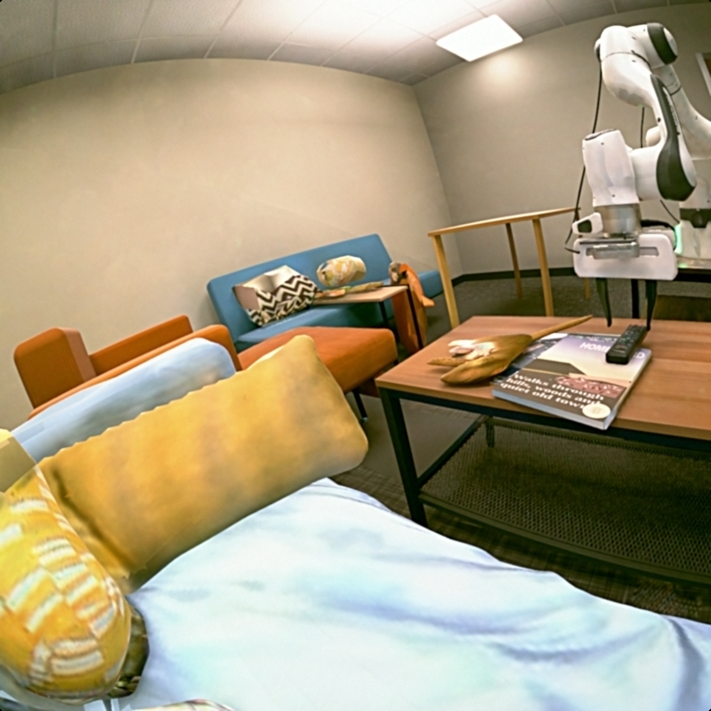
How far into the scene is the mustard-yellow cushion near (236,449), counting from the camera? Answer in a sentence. That's 417mm.
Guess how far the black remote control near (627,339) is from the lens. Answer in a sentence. I'd estimate 493mm.
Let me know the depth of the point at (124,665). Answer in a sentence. It's roughly 213mm from the lens.
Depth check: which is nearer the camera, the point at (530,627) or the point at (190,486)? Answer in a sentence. The point at (530,627) is nearer.
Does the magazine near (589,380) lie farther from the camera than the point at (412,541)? yes
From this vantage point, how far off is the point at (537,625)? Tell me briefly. Close to 209mm.
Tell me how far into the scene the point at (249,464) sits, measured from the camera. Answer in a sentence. Its depth is about 419mm.
